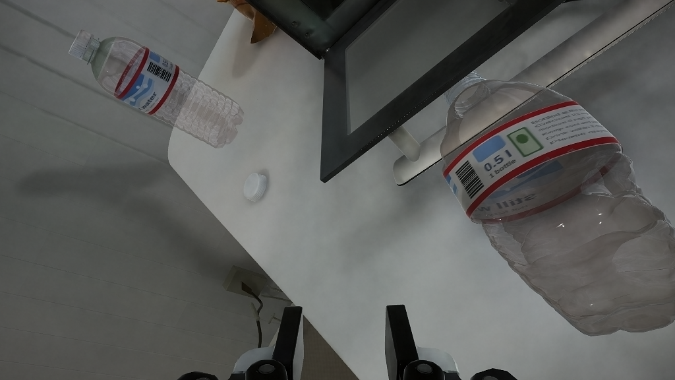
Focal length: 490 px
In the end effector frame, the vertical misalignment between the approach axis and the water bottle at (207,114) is 1.1 inches up.
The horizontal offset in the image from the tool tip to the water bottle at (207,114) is 6.0 inches to the left.
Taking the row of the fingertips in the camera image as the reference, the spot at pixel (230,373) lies below it.
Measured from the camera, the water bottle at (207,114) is 22.3 inches away.
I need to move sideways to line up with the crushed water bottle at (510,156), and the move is 3.3 inches to the right.
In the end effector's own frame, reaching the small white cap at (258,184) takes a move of 3.3 inches to the left, 1.3 inches down and 12.4 inches forward.
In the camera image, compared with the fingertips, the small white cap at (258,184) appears higher.
